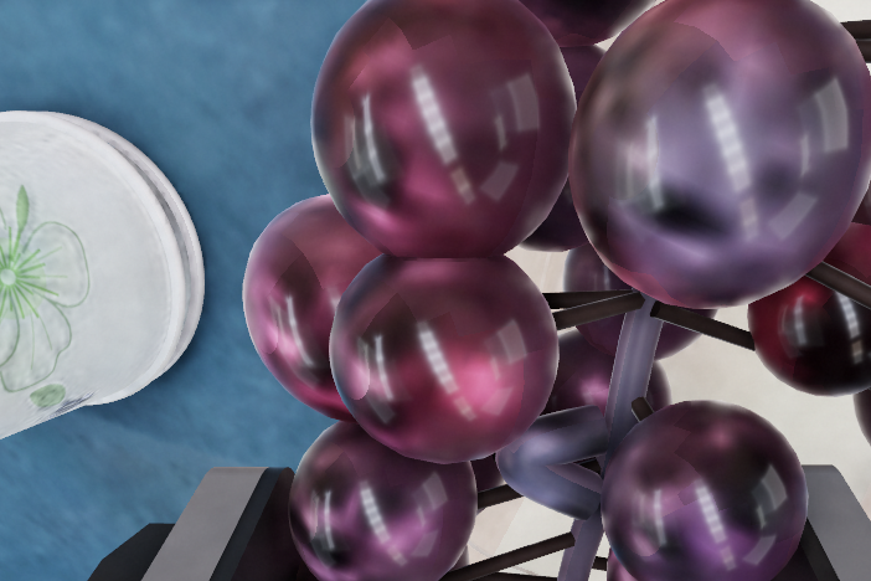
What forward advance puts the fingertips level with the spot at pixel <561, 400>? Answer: 10 mm.
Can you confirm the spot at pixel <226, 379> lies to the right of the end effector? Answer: No.
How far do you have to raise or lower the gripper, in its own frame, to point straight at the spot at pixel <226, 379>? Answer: Down 48 mm.
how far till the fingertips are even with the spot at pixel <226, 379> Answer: 134 mm.
